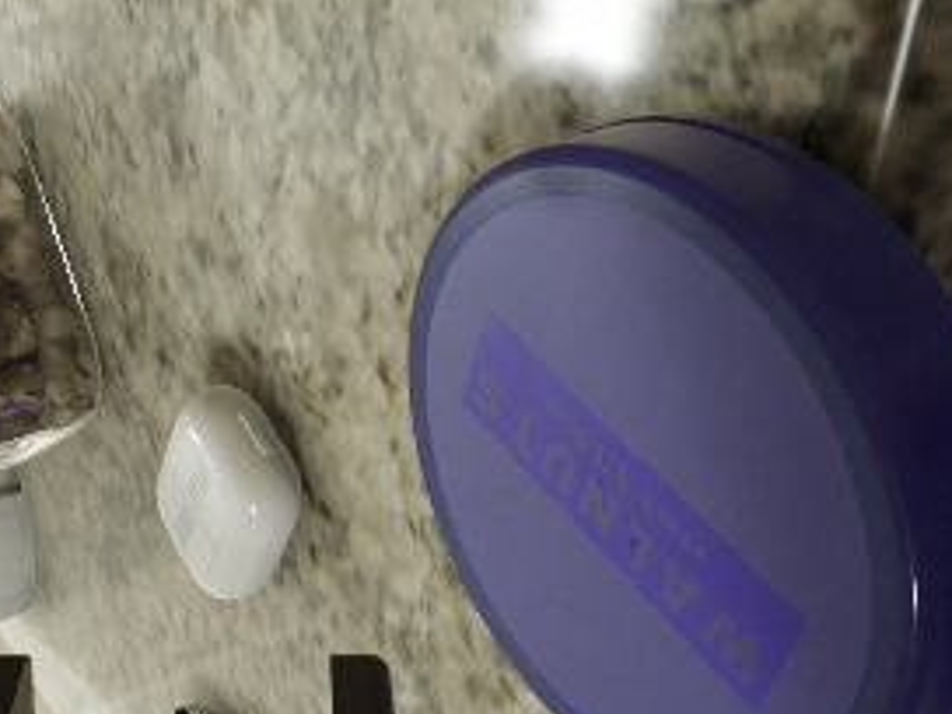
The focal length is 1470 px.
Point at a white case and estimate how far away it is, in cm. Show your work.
Location: (225, 509)
Endpoints: (182, 411), (272, 570)
Apparent size = sqrt((272 - 182)^2 + (570 - 411)^2) = 183 px
Physical size: about 4.9 cm
Depth = focal length * physical size / apparent size = 1470 * 4.9 / 183 = 39.4 cm
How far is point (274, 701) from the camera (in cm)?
43.7
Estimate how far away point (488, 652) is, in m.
0.327
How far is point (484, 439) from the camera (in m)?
0.265
